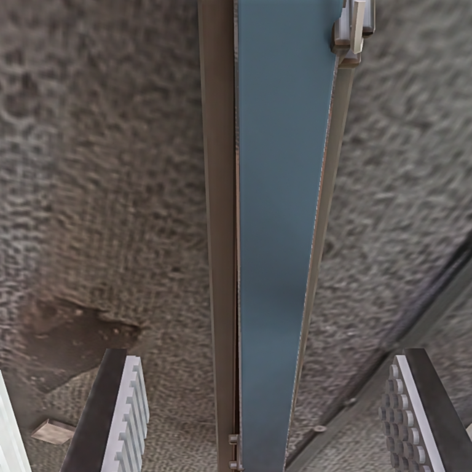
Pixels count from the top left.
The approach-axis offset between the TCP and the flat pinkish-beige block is 0.08 m.
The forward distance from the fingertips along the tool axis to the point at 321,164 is 0.01 m.
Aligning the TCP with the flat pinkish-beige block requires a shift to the left.
